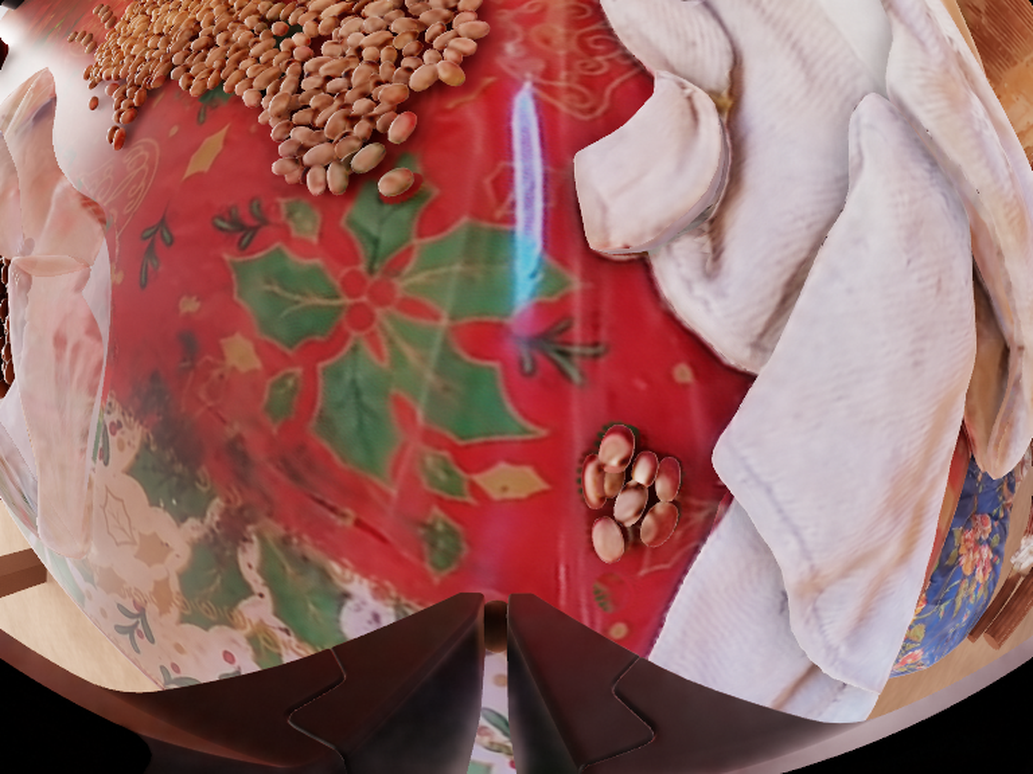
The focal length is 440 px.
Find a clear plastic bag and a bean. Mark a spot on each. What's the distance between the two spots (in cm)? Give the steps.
Clear plastic bag: pixel (49, 481), depth ≈ 8.7 cm
Bean: pixel (667, 479), depth ≈ 9.4 cm
Gap in the image plane ≈ 19.3 cm
Depth gap = 9.4 - 8.7 = 0.7 cm
Straight-line distance = √(gap in the image plane² + depth gap²) = √(19.3² + 0.7²) = 19.3 cm
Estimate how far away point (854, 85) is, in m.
0.069
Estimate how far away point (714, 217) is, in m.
0.094
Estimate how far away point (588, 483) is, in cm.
9.5
